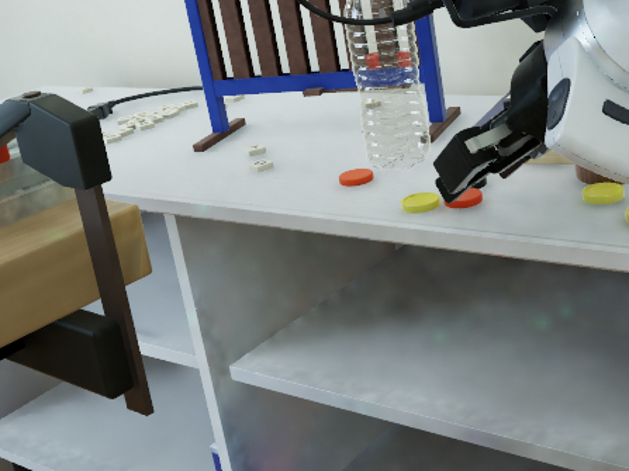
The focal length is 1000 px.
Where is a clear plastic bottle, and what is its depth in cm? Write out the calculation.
Position in the image: (391, 59)
Endpoints: (360, 99), (420, 90)
Span in the image = √((420 − 360)² + (99 − 90)²) = 61 px
Actual span ≈ 5.6 cm
Distance from the camera = focal length × actual span / span in the image = 1000 × 5.6 / 61 = 91.8 cm
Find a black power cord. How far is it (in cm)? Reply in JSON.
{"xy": [102, 110], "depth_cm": 132.0}
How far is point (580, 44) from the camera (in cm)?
59.7
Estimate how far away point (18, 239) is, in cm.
55.1
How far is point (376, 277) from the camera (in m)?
1.177
